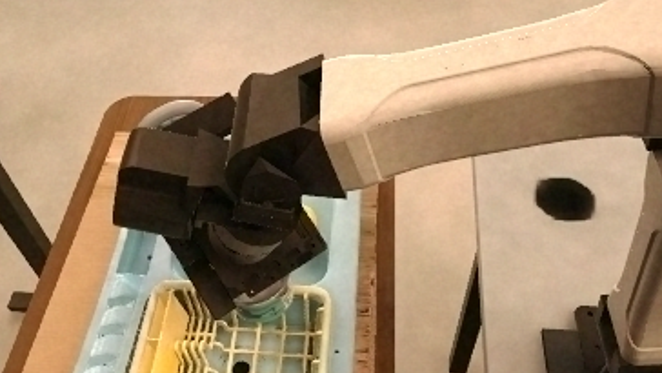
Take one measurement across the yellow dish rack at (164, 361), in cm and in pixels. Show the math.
True span ≈ 18.4 cm
Edge pixels: (138, 340), (329, 353)
Span in pixels = √((329 - 138)² + (353 - 340)²) = 191 px
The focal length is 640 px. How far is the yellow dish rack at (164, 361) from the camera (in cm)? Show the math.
Depth = focal length · true span / span in pixels = 640 · 18.4 / 191 = 61.7 cm
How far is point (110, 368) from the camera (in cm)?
60.4
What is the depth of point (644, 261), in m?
0.438
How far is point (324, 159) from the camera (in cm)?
35.1
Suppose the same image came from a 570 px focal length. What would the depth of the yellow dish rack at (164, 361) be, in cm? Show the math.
Depth = focal length · true span / span in pixels = 570 · 18.4 / 191 = 54.9 cm
